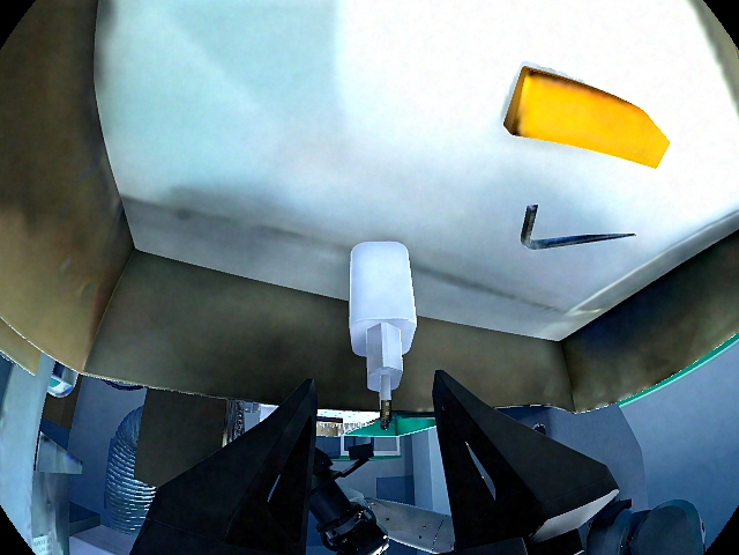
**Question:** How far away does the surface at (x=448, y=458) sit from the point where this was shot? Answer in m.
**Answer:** Depth: 0.087m.

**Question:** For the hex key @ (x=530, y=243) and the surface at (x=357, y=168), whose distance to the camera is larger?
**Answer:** The hex key @ (x=530, y=243), it's more distant.

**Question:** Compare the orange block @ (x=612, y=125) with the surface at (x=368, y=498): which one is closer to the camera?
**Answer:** The orange block @ (x=612, y=125), by the look of it.

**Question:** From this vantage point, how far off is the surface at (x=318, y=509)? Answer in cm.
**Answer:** That's 31.2cm.

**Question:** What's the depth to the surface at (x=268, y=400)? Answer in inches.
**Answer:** About 5.2in from the camera.

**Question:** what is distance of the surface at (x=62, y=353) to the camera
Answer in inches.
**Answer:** Looks like 2.9in.

